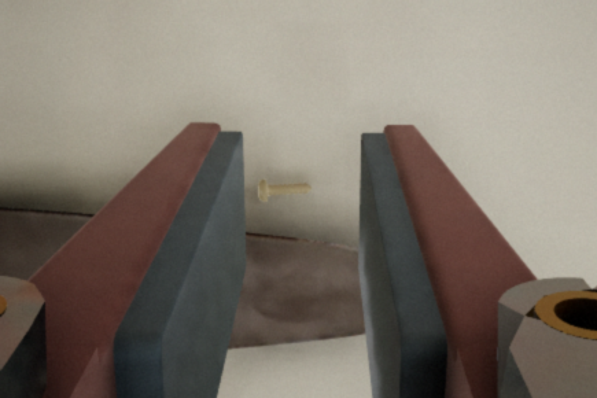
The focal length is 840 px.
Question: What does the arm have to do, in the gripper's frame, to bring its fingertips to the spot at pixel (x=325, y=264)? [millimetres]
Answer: The fingertips need to go 3 mm to the right, 21 mm down and 31 mm forward.

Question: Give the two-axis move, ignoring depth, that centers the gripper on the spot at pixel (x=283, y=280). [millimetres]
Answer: 4 mm to the left and 24 mm down should do it.

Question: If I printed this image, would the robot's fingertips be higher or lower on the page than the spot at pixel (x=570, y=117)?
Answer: The robot's fingertips are lower in the image.

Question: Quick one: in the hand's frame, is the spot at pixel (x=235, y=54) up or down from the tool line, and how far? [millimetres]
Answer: In the end effector's frame, the vertical correction needed to align with the spot at pixel (x=235, y=54) is 14 mm up.

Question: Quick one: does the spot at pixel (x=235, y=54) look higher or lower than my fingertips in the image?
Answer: The spot at pixel (x=235, y=54) is higher in the image.

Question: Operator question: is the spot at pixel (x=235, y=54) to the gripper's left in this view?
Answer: yes

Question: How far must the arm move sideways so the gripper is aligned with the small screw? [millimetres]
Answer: I'd say 4 mm to the left.

